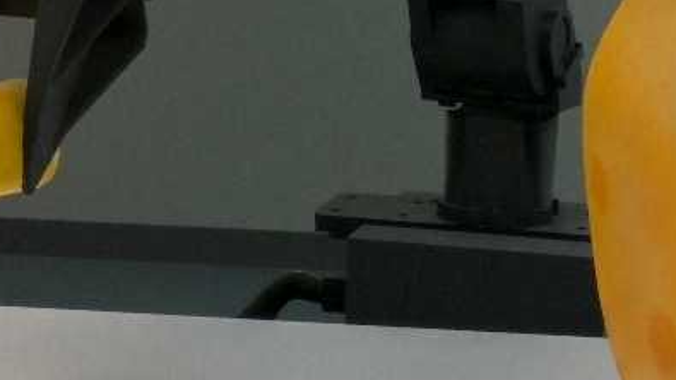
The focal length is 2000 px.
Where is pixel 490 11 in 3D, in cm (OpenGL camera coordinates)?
(8.1, 9.5, -106.2)

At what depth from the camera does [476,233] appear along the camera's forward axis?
1.099 m

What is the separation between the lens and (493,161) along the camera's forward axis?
3.595ft

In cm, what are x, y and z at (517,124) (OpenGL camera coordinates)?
(9.8, 3.6, -109.0)

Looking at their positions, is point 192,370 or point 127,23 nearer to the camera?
point 127,23

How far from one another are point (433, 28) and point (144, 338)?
291 millimetres

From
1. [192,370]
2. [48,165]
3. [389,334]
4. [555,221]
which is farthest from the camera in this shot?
[555,221]

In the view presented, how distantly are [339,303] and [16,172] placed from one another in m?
0.609

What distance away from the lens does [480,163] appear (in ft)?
3.596

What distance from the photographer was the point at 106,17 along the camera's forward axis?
65.9 centimetres

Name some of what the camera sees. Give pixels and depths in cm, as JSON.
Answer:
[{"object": "dark curved tube", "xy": [302, 278], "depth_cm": 119.5}]

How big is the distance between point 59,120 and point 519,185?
1.579 ft

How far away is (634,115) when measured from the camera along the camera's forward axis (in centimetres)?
33.0

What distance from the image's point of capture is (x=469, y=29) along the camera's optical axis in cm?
106.5

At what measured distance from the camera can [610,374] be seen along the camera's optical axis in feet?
2.725

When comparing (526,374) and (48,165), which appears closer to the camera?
(48,165)

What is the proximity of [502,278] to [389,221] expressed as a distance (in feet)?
0.265

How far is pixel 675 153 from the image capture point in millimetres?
321
